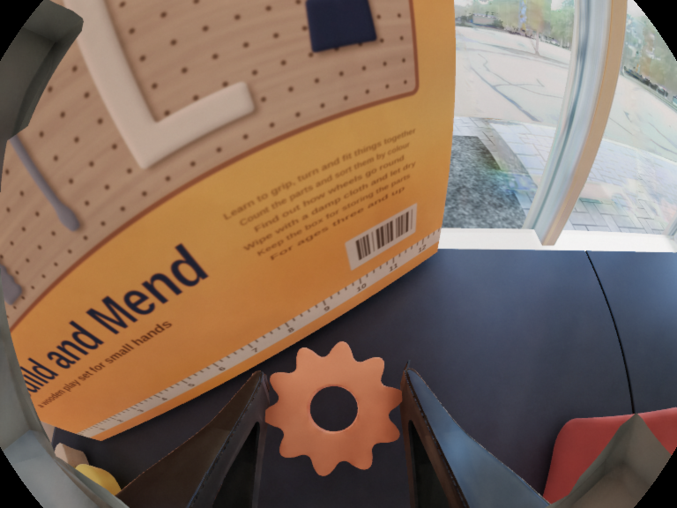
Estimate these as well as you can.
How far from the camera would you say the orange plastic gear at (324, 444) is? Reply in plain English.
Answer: It's roughly 8.1 cm from the lens.
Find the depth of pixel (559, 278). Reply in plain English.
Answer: Looks like 19.2 cm.
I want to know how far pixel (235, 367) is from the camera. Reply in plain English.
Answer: I'd say 17.7 cm.
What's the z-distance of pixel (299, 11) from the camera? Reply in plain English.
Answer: The camera is 6.6 cm from pixel (299, 11).
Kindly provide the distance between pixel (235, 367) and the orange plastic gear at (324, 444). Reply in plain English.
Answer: I'd say 12.1 cm.
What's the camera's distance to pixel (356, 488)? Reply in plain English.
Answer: The camera is 12.5 cm from pixel (356, 488).
